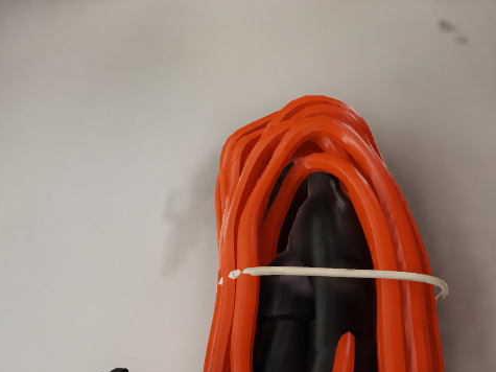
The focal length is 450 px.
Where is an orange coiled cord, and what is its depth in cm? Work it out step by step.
Pixel: (357, 258)
Edges: (217, 235), (420, 235)
Apparent span = 420 - 217 = 203 px
True span: about 6.5 cm
Distance from the camera = focal length * true span / apparent span = 450 * 6.5 / 203 = 14.4 cm
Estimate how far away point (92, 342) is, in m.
0.162
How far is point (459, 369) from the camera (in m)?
0.153
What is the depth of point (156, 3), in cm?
24.7
